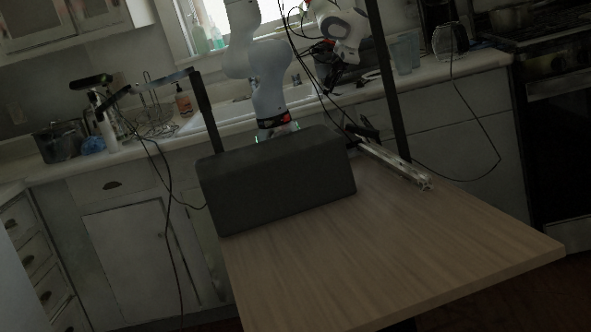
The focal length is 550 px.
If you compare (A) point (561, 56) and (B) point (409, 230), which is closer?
(B) point (409, 230)

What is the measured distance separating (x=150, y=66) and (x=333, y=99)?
1120 mm

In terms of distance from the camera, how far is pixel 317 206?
153.3 cm

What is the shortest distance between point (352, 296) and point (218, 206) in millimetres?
531

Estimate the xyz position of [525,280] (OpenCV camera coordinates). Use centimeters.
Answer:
(94.2, 47.0, 227.0)

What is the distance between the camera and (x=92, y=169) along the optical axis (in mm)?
2301

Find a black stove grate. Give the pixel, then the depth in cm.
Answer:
[508, 37], 223.4 cm

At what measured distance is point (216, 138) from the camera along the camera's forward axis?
5.529 ft

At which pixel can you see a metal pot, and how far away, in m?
(67, 139), 2.462 m

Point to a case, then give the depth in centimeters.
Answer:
(282, 193), 150.0 centimeters

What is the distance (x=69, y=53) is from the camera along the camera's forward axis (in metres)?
2.811

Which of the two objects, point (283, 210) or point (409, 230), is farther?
point (283, 210)

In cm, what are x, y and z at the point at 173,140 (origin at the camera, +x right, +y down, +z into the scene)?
(-49.9, -10.4, 226.5)

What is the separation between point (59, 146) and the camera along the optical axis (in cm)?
245.2

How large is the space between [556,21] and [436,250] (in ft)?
5.116

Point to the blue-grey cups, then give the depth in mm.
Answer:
(401, 59), 2215 mm

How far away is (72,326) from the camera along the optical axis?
2.401 meters

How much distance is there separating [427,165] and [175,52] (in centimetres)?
136.2

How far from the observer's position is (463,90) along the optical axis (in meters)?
2.173

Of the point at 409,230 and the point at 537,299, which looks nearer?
the point at 409,230

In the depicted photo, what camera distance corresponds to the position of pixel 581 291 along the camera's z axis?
6.927 ft
